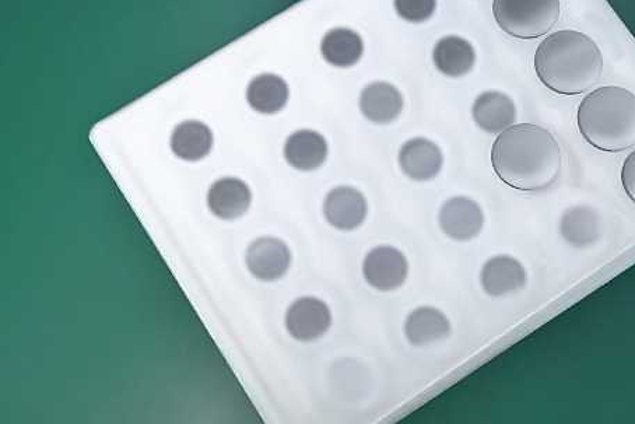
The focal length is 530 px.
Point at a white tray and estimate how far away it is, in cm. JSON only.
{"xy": [358, 230], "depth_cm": 15.7}
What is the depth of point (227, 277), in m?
0.156
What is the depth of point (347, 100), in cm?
16.2
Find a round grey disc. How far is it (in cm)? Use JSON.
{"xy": [523, 156], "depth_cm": 15.7}
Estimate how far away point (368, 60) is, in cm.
16.3
